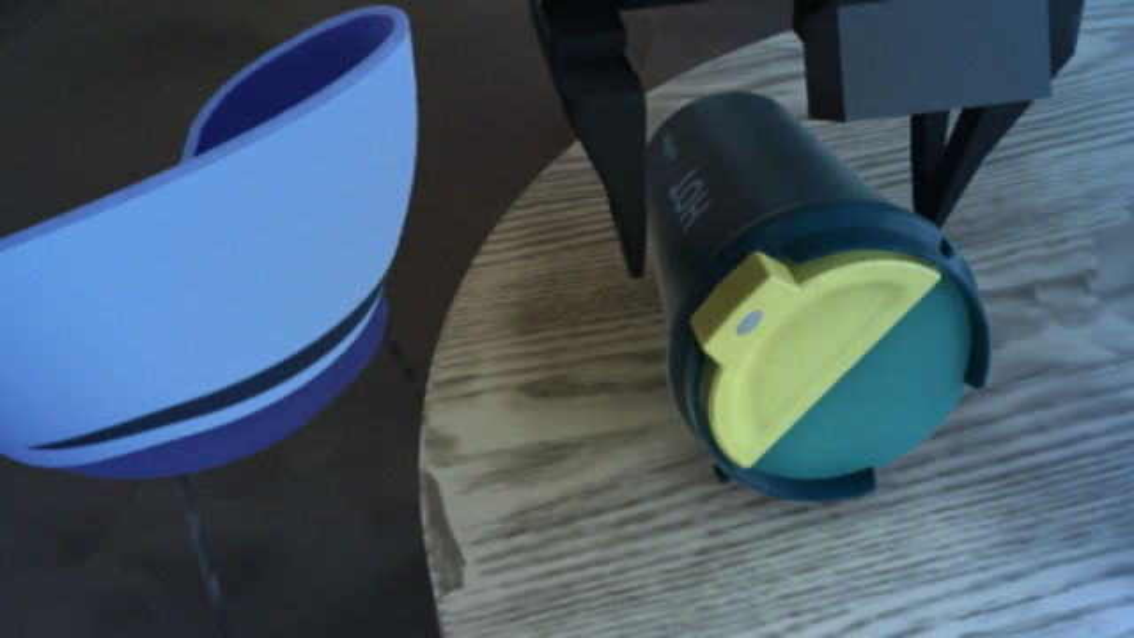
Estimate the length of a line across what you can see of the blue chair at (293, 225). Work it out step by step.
True size ~ 52.6 cm
Edges: (86, 474), (414, 81)
Apparent size = sqrt((414 - 86)**2 + (474 - 81)**2) = 512 px
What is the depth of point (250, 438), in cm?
137.7
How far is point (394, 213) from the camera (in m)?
1.337
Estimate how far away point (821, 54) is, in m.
0.266
